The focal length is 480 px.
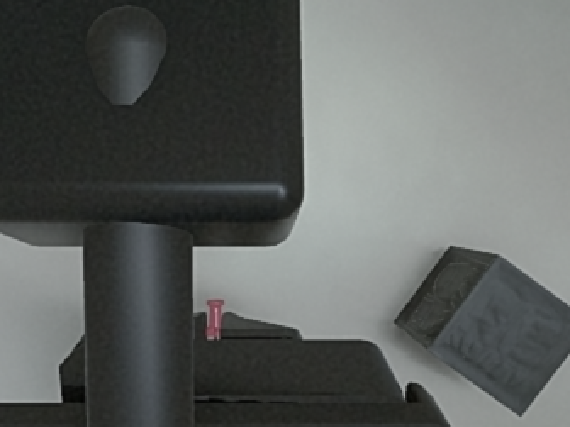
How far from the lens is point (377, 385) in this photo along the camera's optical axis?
90mm

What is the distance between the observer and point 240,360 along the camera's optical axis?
10.1cm

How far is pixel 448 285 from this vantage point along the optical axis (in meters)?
0.246

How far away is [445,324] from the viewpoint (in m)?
0.218

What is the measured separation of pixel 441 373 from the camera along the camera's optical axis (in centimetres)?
27.2

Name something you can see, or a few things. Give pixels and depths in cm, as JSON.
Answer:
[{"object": "dark grey block", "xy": [496, 326], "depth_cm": 22.0}]

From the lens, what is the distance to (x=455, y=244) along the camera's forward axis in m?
0.272

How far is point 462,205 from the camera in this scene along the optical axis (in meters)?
0.272

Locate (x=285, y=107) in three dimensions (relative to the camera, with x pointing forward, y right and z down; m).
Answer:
(0.056, 0.000, -0.012)

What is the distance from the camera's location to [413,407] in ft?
0.283
